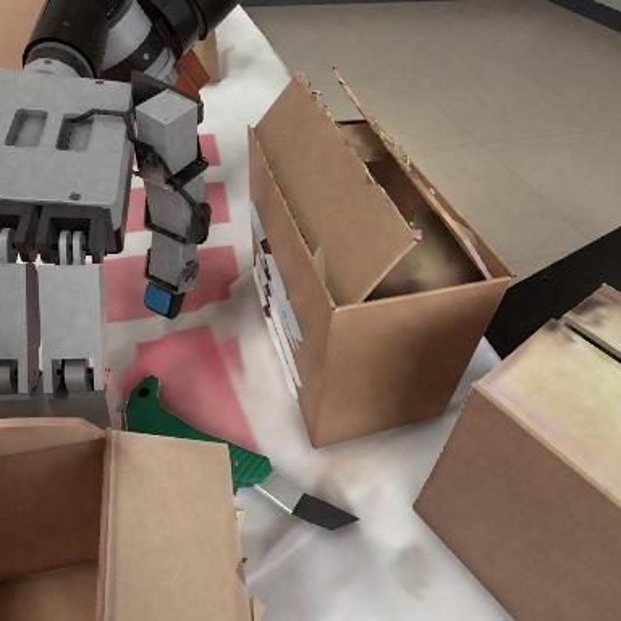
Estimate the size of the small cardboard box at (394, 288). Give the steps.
Real size: about 25.2 cm
Edge pixels: (345, 82), (426, 420)
Size in the image = sqrt((426 - 345)^2 + (420 - 82)^2) = 348 px
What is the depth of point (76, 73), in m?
0.307
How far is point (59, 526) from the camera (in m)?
0.244
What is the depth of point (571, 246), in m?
1.314
